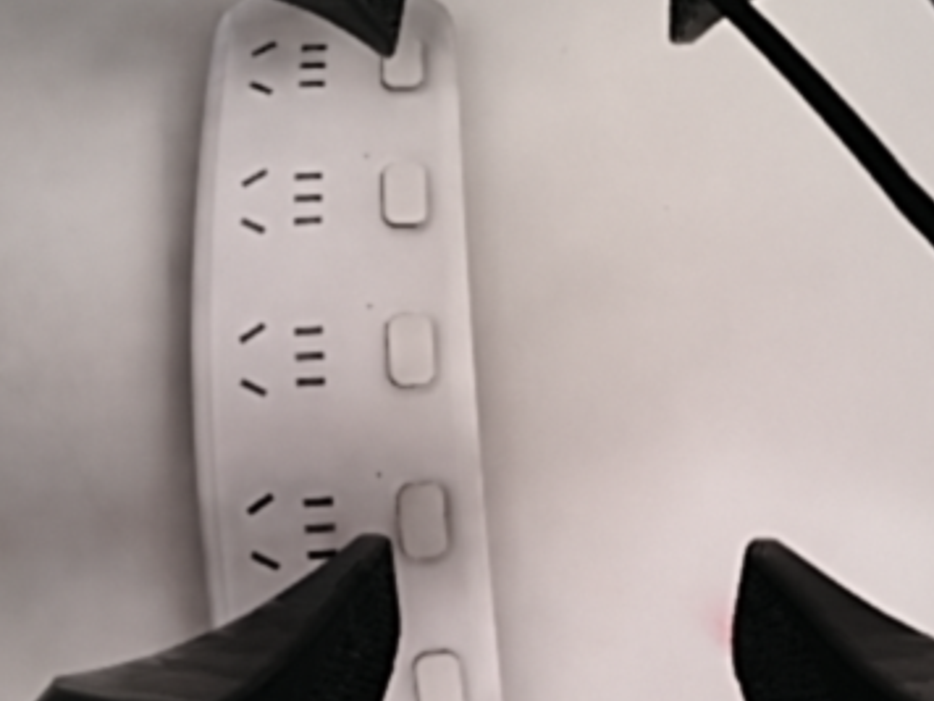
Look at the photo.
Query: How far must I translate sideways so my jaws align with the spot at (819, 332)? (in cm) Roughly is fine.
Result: Right 9 centimetres.
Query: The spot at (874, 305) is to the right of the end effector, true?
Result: Yep.
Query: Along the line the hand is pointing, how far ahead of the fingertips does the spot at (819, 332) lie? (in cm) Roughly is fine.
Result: 13 centimetres.
